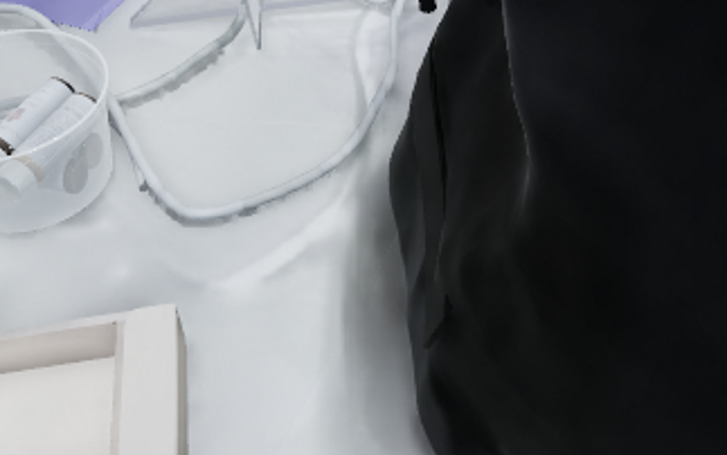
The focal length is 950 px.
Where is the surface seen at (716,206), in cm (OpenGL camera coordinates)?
(8.6, 0.5, -23.0)

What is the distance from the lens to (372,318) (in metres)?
0.511

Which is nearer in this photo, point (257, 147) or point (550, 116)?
point (550, 116)

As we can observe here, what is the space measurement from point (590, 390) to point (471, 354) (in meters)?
0.066

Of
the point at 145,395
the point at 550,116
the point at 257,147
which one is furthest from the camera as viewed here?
the point at 257,147

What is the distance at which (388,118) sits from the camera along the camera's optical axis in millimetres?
617

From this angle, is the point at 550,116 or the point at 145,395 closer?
the point at 550,116

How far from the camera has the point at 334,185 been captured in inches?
22.80

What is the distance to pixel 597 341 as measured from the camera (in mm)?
308

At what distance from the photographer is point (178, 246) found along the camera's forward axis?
554mm

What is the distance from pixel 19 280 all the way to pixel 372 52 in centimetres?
28.1

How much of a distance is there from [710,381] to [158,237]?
1.190 ft

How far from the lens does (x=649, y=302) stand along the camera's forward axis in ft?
0.912

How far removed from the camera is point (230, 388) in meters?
0.488

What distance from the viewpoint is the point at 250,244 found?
1.810 feet

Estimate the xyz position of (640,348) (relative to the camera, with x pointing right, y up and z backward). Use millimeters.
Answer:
(84, -36, -291)

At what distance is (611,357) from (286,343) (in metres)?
0.232
